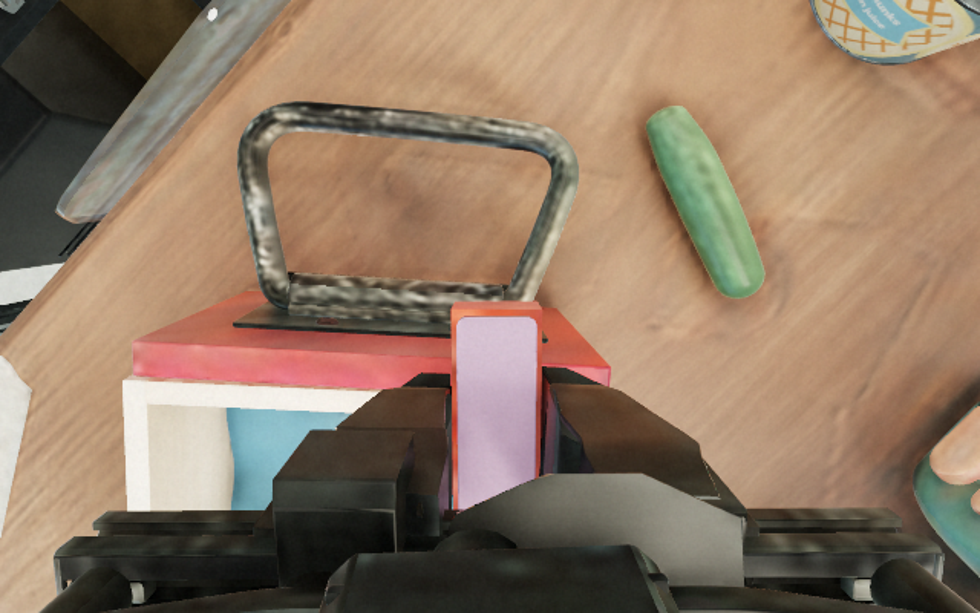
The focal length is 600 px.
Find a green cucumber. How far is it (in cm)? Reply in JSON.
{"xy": [714, 236], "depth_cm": 20.9}
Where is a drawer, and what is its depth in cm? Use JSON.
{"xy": [343, 367], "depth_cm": 14.3}
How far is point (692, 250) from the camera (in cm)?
22.8
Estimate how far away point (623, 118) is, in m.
0.219
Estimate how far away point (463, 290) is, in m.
0.180
